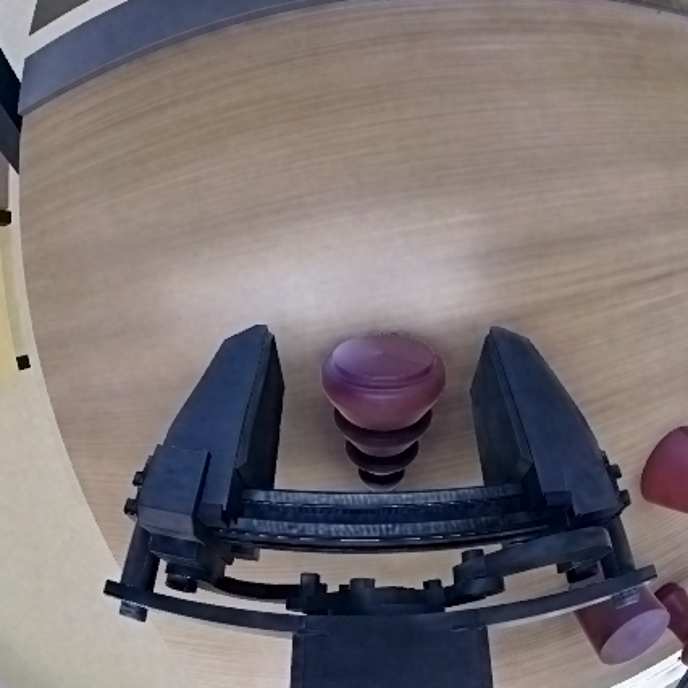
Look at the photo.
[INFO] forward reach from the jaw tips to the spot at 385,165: 51 mm
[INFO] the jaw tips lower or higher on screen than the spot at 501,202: lower
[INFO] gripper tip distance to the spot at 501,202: 65 mm
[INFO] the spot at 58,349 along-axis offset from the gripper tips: 17 mm
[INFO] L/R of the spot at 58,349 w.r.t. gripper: left
